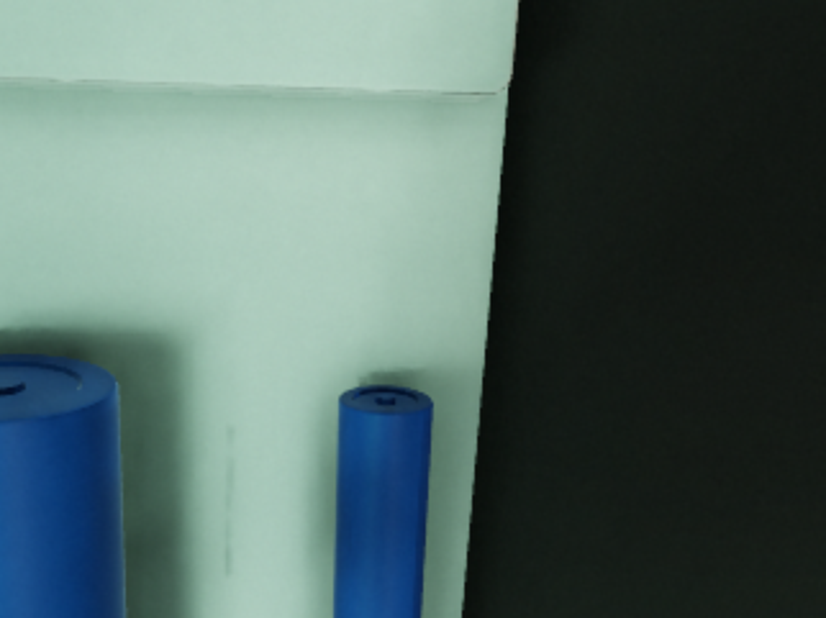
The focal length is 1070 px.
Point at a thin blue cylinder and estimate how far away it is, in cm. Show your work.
Pixel: (396, 450)
Edge pixels: (334, 542), (425, 547)
Size in pixels = √((425 - 334)² + (547 - 542)²) = 91 px
Physical size ≈ 1.4 cm
Distance = focal length · physical size / size in pixels = 1070 · 1.4 / 91 = 16.5 cm
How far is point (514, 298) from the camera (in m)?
0.173
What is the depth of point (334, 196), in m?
0.159
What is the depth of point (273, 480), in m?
0.174
